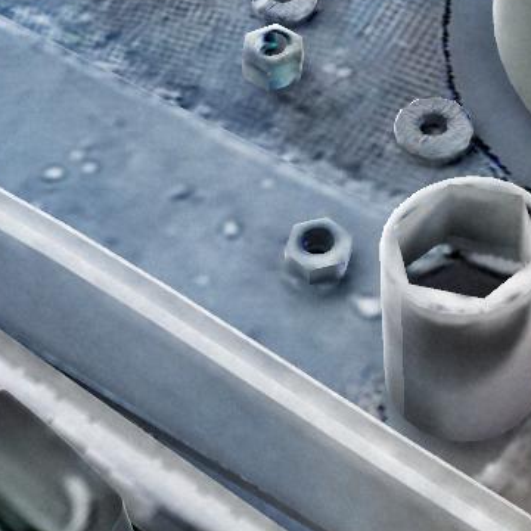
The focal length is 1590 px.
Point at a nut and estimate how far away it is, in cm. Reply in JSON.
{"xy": [342, 250], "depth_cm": 38.5}
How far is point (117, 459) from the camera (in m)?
0.360
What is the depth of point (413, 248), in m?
0.344
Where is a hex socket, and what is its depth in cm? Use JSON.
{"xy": [459, 381], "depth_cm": 33.9}
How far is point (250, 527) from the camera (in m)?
0.346
